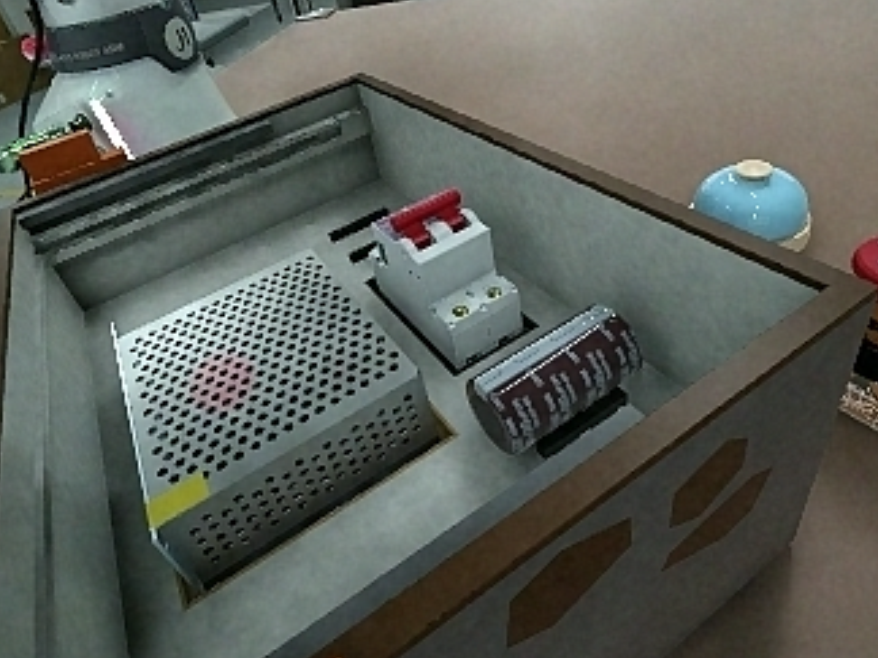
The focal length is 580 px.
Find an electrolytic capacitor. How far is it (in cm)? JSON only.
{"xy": [546, 396], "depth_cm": 19.7}
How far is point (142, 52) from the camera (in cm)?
48.6
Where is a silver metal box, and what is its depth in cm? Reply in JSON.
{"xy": [228, 480], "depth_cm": 18.7}
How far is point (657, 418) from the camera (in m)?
0.13
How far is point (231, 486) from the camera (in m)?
0.19
